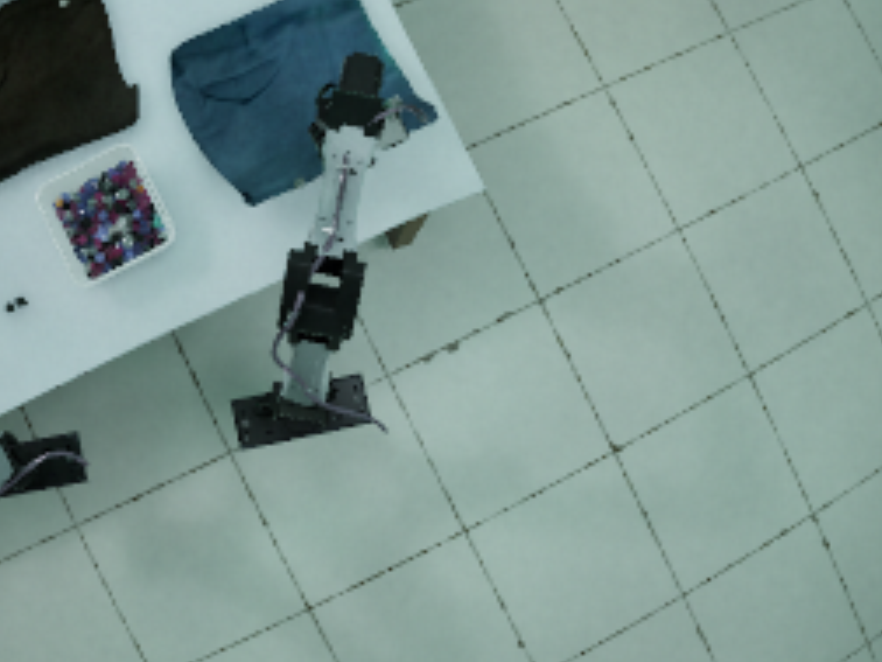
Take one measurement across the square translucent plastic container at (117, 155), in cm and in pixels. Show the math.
Actual span ≈ 18.3 cm
Edge pixels: (53, 241), (157, 189)
Span in pixels = √((157 - 53)² + (241 - 189)²) = 116 px
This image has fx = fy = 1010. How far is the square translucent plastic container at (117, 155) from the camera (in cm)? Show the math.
Depth = focal length · actual span / span in pixels = 1010 · 18.3 / 116 = 159.3 cm
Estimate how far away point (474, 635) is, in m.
1.849
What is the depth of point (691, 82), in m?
2.059
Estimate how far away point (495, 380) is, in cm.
192.3
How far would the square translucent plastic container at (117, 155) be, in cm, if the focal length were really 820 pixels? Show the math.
Depth = focal length · actual span / span in pixels = 820 · 18.3 / 116 = 129.4 cm
